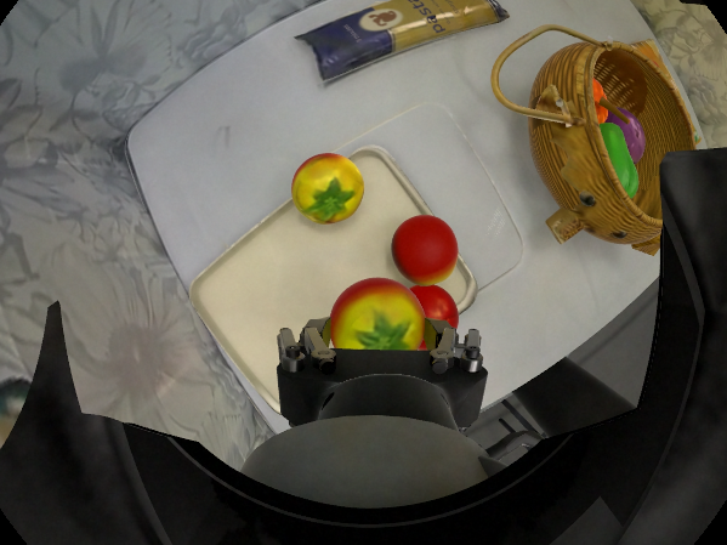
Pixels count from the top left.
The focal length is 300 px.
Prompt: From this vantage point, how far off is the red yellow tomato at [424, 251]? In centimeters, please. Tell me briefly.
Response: Somewhere near 26.3 centimeters.

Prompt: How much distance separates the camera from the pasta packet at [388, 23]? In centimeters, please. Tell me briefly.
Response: That's 27.6 centimeters.

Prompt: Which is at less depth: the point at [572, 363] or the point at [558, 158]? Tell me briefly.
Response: The point at [558, 158] is closer.

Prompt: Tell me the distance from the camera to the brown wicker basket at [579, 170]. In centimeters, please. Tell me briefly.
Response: The brown wicker basket at [579, 170] sits about 21.4 centimeters away.

